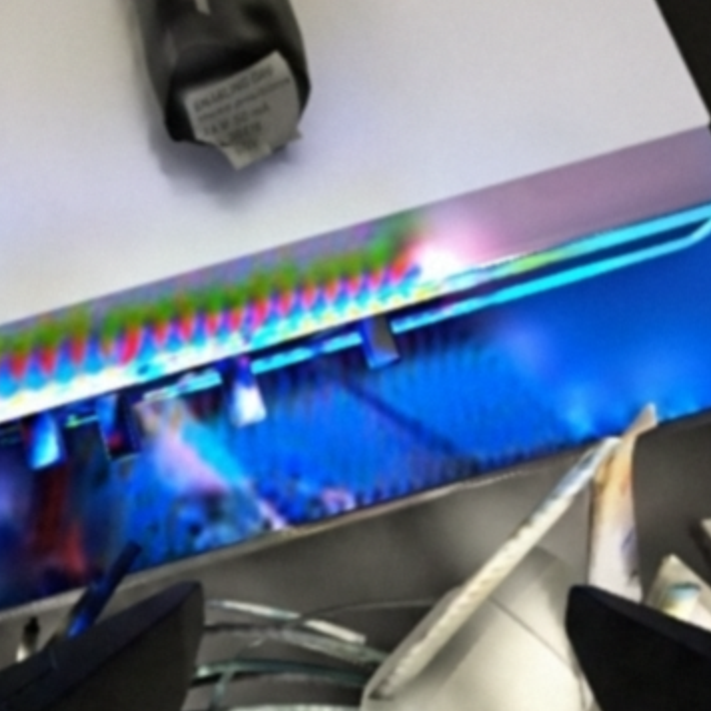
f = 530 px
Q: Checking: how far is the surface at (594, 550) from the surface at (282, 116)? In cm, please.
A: Looks like 17 centimeters.
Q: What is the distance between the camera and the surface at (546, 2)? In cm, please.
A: 24 centimeters from the camera.
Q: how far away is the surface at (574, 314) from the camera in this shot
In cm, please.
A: Its depth is about 23 centimeters.
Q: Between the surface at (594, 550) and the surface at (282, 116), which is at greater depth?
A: It would be the surface at (282, 116).
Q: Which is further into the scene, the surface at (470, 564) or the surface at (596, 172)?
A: The surface at (470, 564) is more distant.
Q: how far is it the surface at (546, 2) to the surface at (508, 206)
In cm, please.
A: It comes to 8 centimeters.
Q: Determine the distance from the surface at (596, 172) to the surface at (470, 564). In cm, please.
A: Just about 19 centimeters.
